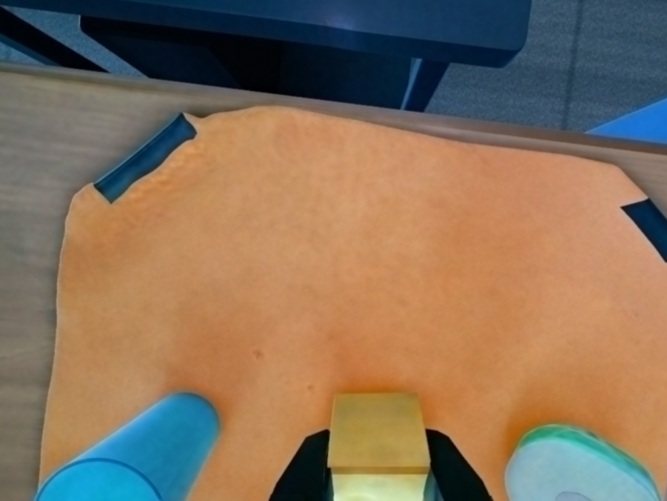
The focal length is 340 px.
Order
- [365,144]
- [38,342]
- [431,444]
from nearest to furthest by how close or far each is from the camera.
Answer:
[431,444] → [365,144] → [38,342]

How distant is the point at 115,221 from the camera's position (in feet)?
0.530

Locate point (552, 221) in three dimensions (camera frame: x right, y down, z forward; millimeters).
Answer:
(103, -14, 146)

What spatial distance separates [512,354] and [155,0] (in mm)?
257

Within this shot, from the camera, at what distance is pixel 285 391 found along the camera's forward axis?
0.164 metres

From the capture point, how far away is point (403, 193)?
151 mm

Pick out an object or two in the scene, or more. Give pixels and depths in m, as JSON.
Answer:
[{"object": "blue cup", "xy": [107, 483], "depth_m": 0.143}, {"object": "yellow cheese wedge", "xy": [384, 467], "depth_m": 0.119}]

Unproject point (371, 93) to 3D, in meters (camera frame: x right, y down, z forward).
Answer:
(0.094, -0.358, 0.749)

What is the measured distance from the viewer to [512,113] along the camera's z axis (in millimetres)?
858

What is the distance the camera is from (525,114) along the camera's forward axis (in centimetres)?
85.5

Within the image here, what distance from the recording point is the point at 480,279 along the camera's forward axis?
0.496ft

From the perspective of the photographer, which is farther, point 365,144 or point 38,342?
point 38,342

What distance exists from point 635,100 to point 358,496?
1.181m

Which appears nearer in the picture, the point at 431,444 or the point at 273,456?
the point at 431,444

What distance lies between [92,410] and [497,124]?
0.232 metres

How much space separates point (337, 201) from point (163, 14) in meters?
0.150

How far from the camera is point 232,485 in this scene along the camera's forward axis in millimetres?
170

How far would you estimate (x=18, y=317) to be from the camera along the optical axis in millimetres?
175
